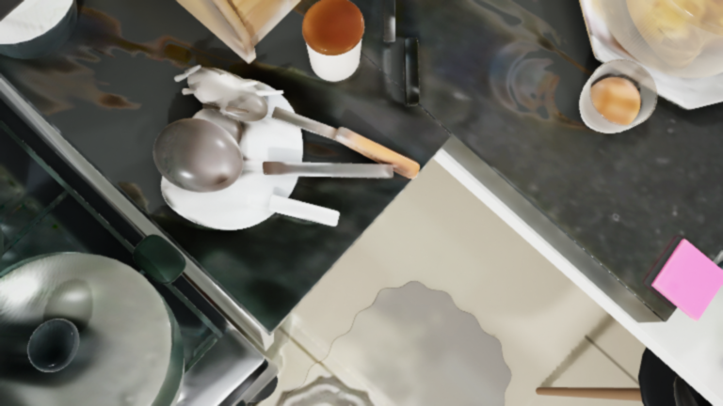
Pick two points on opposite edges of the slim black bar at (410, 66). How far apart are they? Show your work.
Real size ≈ 8.7 cm
Opposite edges: (410, 37), (411, 106)
Size in pixels = √((411 − 410)² + (106 − 37)²) = 69 px
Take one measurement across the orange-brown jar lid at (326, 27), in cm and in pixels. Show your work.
Real size ≈ 6.9 cm
Opposite edges: (302, 27), (364, 27)
Size in pixels = 364 − 302 = 62 px
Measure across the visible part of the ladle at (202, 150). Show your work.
Real size ≈ 9.5 cm
Opposite edges: (153, 150), (240, 150)
Size in pixels = 240 − 153 = 87 px
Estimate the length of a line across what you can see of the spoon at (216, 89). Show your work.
Real size ≈ 11.1 cm
Opposite edges: (175, 76), (268, 107)
Size in pixels = √((268 − 175)² + (107 − 76)²) = 98 px
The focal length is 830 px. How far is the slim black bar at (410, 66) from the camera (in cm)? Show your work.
Depth = focal length × real size / size in pixels = 830 × 8.7 / 69 = 104.7 cm
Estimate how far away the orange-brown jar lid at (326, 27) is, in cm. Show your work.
Depth = focal length × real size / size in pixels = 830 × 6.9 / 62 = 92.4 cm
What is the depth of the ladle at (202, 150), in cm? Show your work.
Depth = focal length × real size / size in pixels = 830 × 9.5 / 87 = 90.6 cm
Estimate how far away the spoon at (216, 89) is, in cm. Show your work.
Depth = focal length × real size / size in pixels = 830 × 11.1 / 98 = 94.0 cm
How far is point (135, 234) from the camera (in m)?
1.002
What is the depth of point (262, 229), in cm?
95.6
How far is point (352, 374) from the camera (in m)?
1.798
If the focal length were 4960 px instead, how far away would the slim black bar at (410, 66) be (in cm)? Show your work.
Depth = focal length × real size / size in pixels = 4960 × 8.7 / 69 = 625.4 cm
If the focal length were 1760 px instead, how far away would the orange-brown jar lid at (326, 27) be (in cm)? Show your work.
Depth = focal length × real size / size in pixels = 1760 × 6.9 / 62 = 195.9 cm
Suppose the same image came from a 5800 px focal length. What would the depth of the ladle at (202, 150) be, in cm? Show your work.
Depth = focal length × real size / size in pixels = 5800 × 9.5 / 87 = 633.3 cm
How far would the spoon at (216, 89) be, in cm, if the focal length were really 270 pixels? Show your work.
Depth = focal length × real size / size in pixels = 270 × 11.1 / 98 = 30.6 cm
